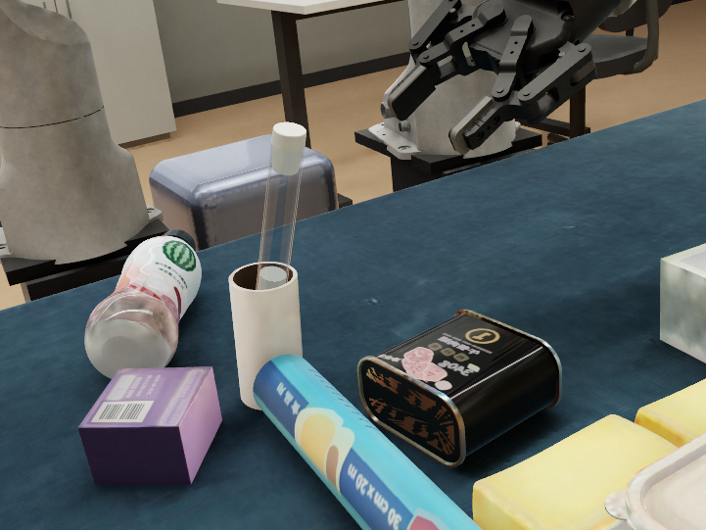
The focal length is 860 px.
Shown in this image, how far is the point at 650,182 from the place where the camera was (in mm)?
956

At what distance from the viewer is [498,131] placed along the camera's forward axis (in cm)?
108.5

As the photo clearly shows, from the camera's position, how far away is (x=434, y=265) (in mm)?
809

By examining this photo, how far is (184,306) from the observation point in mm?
724

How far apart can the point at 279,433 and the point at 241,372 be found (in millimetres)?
52

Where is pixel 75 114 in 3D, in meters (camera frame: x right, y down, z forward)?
(-0.274, -0.149, 0.855)

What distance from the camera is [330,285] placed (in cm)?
79.1

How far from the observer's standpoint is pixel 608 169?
1.01 meters

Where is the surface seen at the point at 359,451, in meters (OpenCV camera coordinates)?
(0.004, 0.104, 0.481)

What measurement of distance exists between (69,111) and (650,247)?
1.879 feet

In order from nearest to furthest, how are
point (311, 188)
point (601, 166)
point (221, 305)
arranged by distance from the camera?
point (221, 305) → point (601, 166) → point (311, 188)

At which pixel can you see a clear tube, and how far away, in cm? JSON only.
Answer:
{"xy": [282, 166], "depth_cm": 52.1}

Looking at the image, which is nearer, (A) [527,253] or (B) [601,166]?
(A) [527,253]

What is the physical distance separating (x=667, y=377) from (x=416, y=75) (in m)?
0.28

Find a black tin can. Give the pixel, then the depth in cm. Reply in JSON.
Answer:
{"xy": [515, 371], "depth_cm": 53.9}

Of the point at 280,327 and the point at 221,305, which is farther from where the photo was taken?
the point at 221,305

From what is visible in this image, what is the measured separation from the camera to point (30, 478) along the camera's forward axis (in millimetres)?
563

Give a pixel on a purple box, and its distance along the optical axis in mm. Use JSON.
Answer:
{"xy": [164, 411], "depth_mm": 538}

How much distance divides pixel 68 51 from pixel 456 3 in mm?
401

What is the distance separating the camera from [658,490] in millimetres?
415
